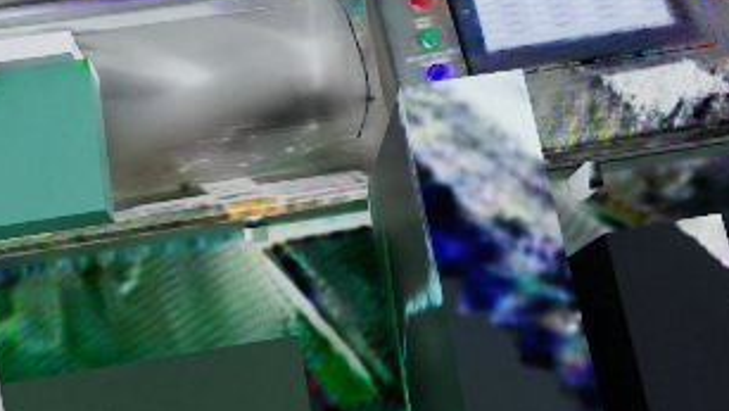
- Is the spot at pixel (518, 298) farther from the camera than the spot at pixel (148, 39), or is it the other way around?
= spot at pixel (148, 39)
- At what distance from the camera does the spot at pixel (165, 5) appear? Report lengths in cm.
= 124.7
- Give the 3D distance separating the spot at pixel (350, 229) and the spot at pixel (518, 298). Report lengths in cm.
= 38.2
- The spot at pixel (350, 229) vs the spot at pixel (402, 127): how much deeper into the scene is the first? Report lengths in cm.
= 30.4
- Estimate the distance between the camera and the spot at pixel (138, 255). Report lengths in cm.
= 111.6
